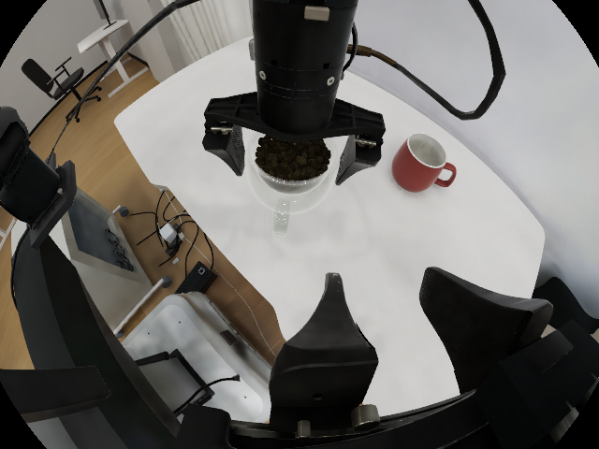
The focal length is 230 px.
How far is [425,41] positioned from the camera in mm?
360

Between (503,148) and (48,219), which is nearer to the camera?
(48,219)

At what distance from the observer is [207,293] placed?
1.058 m

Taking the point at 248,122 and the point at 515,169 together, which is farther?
the point at 515,169

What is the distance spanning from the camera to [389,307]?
338mm

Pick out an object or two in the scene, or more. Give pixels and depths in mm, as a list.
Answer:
- red cup [419,152]: 414 mm
- power adapter cube [166,234]: 1078 mm
- clear coffee cup [293,200]: 214 mm

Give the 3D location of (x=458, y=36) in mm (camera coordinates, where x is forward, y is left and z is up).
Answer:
(294, -334, 395)

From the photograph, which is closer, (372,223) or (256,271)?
(256,271)

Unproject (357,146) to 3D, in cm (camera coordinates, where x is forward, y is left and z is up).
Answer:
(18.1, -4.7, 6.4)

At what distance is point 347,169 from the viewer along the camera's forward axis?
206 millimetres

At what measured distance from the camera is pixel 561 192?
30.3cm

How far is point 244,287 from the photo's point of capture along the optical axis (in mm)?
1073

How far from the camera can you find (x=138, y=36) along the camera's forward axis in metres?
0.078

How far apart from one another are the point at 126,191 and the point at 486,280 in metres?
1.853

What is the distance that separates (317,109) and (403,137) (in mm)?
426

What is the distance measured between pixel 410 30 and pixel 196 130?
1.842ft

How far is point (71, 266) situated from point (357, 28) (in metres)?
0.838

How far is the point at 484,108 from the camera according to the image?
0.088 metres
